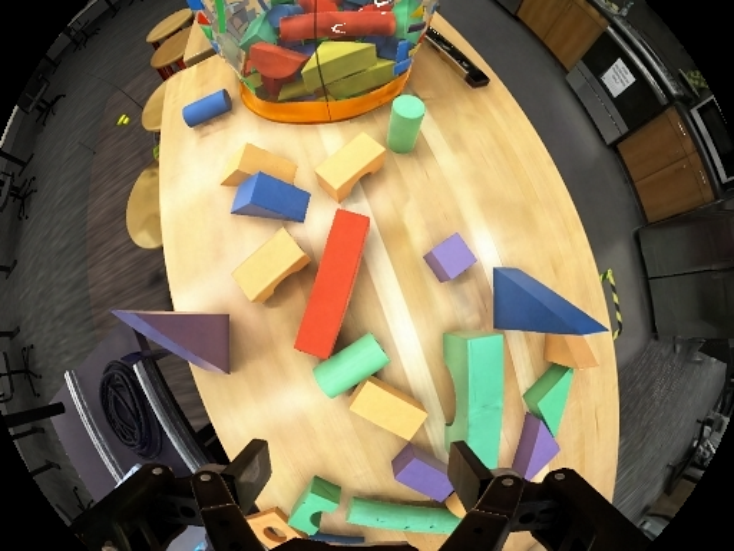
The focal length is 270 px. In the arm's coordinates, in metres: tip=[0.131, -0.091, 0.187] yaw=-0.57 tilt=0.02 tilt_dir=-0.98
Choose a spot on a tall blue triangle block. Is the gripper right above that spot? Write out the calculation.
Tall blue triangle block: pixel (555, 312)
Spot straight below the gripper: (360, 380)
Offset right in the image: about 0.161 m
Offset up in the image: about 0.066 m
Image right, in the arm's axes = (cos(yaw), sin(yaw)) = (cos(-0.57), sin(-0.57)) = (0.842, -0.540)
Image up, in the arm's axes = (-sin(yaw), cos(yaw)) = (0.540, 0.842)
Move = offset right * image right + offset up * image up = 0.161 * (0.842, -0.540) + 0.066 * (0.540, 0.842) = (0.171, -0.031) m
New position = tip + move = (0.131, -0.091) + (0.171, -0.031) = (0.302, -0.122) m
Distance to move = sqrt(0.171^2 + (-0.031)^2) = 0.174 m
Lined up (within 0.02 m)? 0.174 >= 0.02, so no
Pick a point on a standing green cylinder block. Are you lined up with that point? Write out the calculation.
Standing green cylinder block: pixel (410, 108)
Spot straight below the gripper: (360, 380)
Offset right in the image: about 0.051 m
Offset up in the image: about 0.282 m
Image right, in the arm's axes = (cos(yaw), sin(yaw)) = (cos(-0.57), sin(-0.57)) = (0.842, -0.540)
Image up, in the arm's axes = (-sin(yaw), cos(yaw)) = (0.540, 0.842)
Move = offset right * image right + offset up * image up = 0.051 * (0.842, -0.540) + 0.282 * (0.540, 0.842) = (0.195, 0.210) m
New position = tip + move = (0.131, -0.091) + (0.195, 0.210) = (0.326, 0.119) m
Distance to move = sqrt(0.195^2 + 0.210^2) = 0.287 m
Lined up (within 0.02 m)? 0.287 >= 0.02, so no
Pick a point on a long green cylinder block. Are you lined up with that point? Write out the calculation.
Long green cylinder block: pixel (389, 515)
Spot straight below the gripper: (360, 380)
Offset right in the image: about 0.034 m
Offset up in the image: about -0.186 m
Image right, in the arm's axes = (cos(yaw), sin(yaw)) = (cos(-0.57), sin(-0.57)) = (0.842, -0.540)
Image up, in the arm's axes = (-sin(yaw), cos(yaw)) = (0.540, 0.842)
Move = offset right * image right + offset up * image up = 0.034 * (0.842, -0.540) + (-0.186) * (0.540, 0.842) = (-0.072, -0.175) m
New position = tip + move = (0.131, -0.091) + (-0.072, -0.175) = (0.059, -0.266) m
Distance to move = sqrt((-0.072)^2 + (-0.175)^2) = 0.189 m
Lined up (within 0.02 m)? 0.189 >= 0.02, so no
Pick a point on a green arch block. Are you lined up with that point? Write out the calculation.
Green arch block: pixel (469, 372)
Spot straight below the gripper: (360, 380)
Offset right in the image: about 0.096 m
Offset up in the image: about 0.015 m
Image right, in the arm's axes = (cos(yaw), sin(yaw)) = (cos(-0.57), sin(-0.57)) = (0.842, -0.540)
Image up, in the arm's axes = (-sin(yaw), cos(yaw)) = (0.540, 0.842)
Move = offset right * image right + offset up * image up = 0.096 * (0.842, -0.540) + 0.015 * (0.540, 0.842) = (0.089, -0.039) m
New position = tip + move = (0.131, -0.091) + (0.089, -0.039) = (0.220, -0.130) m
Distance to move = sqrt(0.089^2 + (-0.039)^2) = 0.097 m
Lined up (within 0.02 m)? 0.097 >= 0.02, so no
